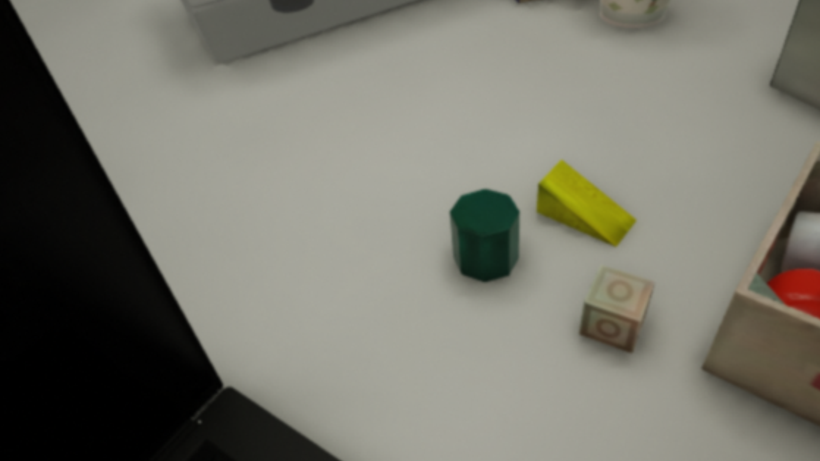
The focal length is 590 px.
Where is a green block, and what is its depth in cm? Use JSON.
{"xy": [492, 259], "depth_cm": 34.8}
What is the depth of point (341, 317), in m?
0.354
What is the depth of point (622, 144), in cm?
44.3
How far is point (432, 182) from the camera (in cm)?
43.4
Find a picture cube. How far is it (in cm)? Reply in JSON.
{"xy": [618, 306], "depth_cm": 30.3}
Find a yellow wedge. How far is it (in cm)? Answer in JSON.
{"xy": [600, 220], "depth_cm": 37.7}
